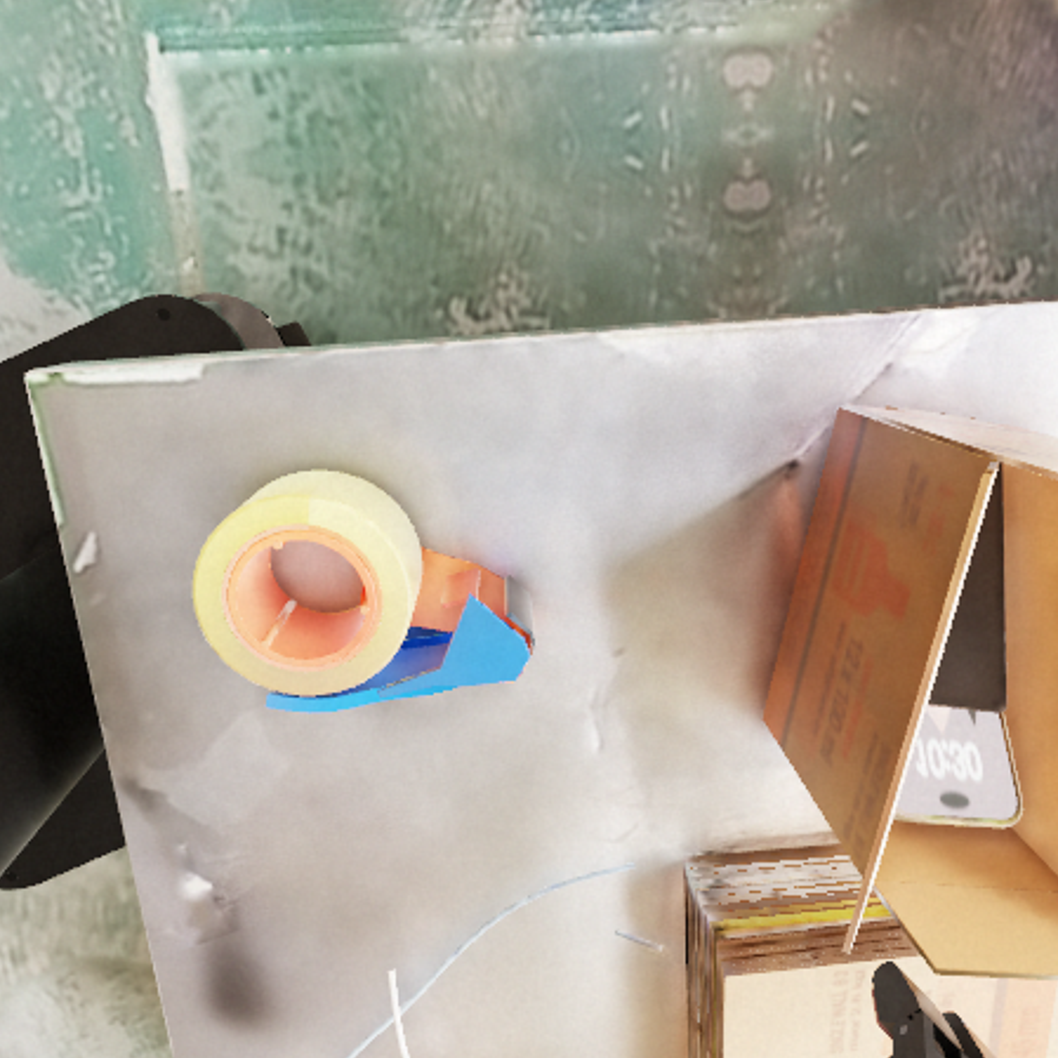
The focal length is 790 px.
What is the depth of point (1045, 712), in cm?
42.1
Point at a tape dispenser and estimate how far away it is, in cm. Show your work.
Position in the image: (302, 656)
Endpoints: (195, 611), (478, 565)
Span in pixels = sqrt((478 - 195)^2 + (611 - 565)^2) = 287 px
Real span: about 15.4 cm
Depth = focal length * real span / span in pixels = 790 * 15.4 / 287 = 42.4 cm
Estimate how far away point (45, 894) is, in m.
1.392
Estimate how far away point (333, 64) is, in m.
1.072
